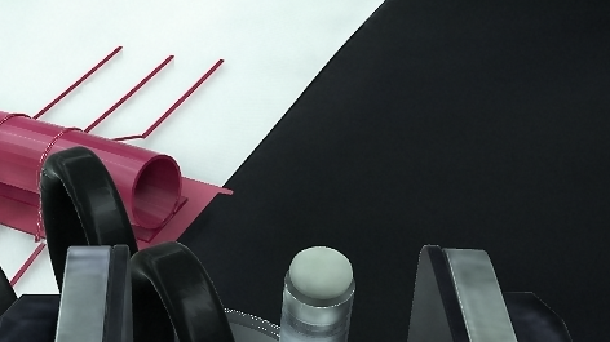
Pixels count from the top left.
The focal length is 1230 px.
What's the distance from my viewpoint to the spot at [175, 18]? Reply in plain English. Around 52.8 cm.
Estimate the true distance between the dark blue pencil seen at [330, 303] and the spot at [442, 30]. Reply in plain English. Best guess: 35.5 cm.
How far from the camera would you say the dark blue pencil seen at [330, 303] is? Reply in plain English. Its depth is about 12.5 cm.
